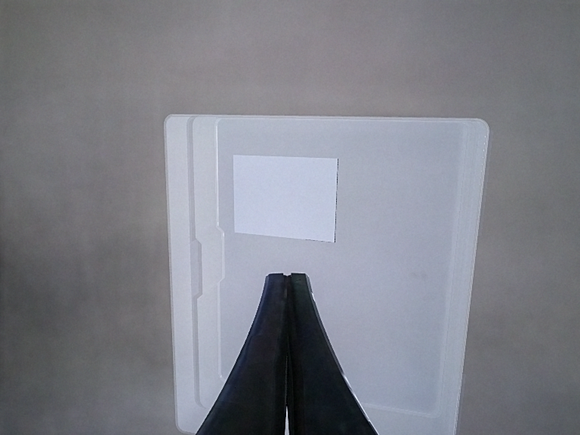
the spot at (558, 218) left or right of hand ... Right
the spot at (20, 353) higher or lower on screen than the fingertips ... Lower
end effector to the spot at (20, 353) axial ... 3.4 cm
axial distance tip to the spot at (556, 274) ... 1.5 cm
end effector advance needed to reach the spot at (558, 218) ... 2.5 cm
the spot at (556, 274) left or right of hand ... Right
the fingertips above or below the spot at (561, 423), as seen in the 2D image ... Above
